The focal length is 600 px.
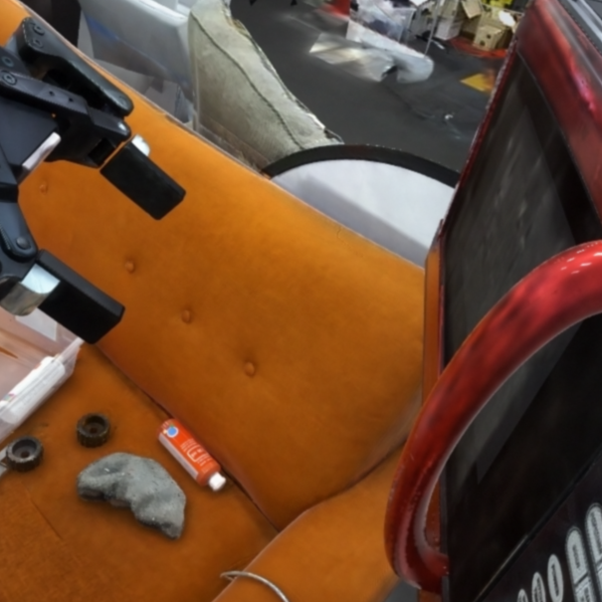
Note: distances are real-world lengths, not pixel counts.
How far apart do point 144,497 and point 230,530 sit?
0.528ft

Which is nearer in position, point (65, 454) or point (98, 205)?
point (65, 454)

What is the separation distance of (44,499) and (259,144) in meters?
0.80

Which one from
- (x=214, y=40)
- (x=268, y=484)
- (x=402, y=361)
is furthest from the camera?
(x=214, y=40)

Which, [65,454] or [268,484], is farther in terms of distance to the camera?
[65,454]

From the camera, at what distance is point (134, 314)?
117.2cm

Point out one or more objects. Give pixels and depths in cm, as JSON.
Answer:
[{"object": "orange bottle", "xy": [199, 460], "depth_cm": 108.7}, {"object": "dark ridged cylinder", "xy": [92, 423], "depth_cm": 114.1}]

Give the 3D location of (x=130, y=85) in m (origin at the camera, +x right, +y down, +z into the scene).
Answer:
(-0.548, -0.695, 1.928)

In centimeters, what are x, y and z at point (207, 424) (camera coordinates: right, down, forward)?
(-16.9, 22.3, 108.6)

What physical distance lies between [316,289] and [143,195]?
0.70 meters

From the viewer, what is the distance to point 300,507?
100.4cm

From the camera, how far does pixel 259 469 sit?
1018 millimetres

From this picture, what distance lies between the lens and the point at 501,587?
0.24 meters

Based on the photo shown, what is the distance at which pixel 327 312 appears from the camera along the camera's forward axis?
3.186 feet

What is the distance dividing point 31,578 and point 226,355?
0.45m

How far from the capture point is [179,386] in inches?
43.99

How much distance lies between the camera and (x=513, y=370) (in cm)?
21.0

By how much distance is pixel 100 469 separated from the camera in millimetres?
1028
